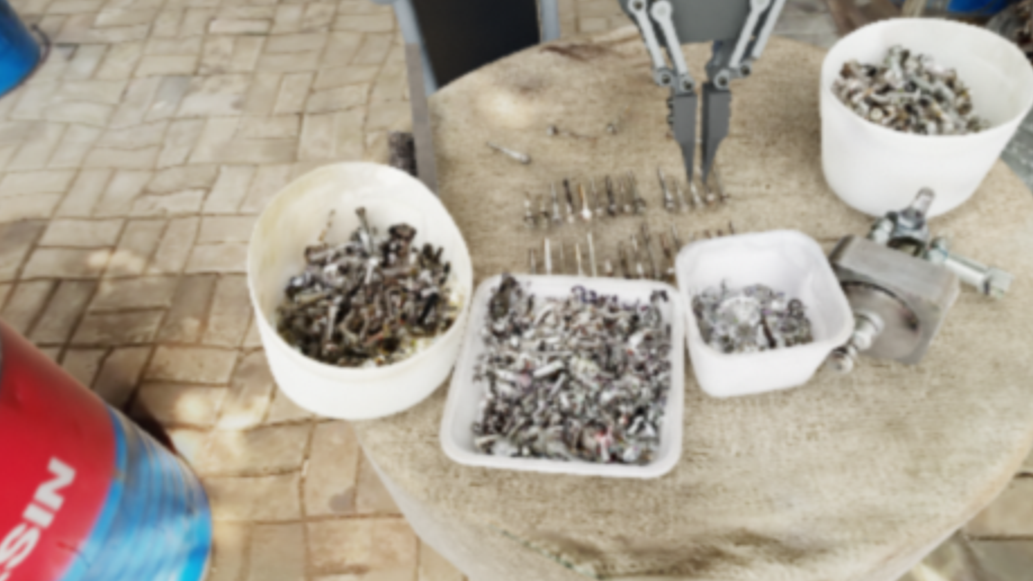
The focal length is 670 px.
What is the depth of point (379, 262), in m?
0.49
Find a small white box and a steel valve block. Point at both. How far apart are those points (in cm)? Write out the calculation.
Small white box: pixel (802, 269), depth ≈ 47.1 cm
Steel valve block: pixel (881, 284), depth ≈ 43.4 cm
Gap in the image plane ≈ 4.1 cm
Depth gap = 47.1 − 43.4 = 3.7 cm
Straight-line distance = √(gap in the image plane² + depth gap²) = √(4.1² + 3.7²) = 5.5 cm
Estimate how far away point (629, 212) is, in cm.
56.9
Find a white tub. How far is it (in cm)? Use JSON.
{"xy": [998, 70], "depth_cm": 53.4}
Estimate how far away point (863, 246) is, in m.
0.45
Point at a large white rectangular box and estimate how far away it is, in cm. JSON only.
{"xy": [451, 438], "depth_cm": 40.9}
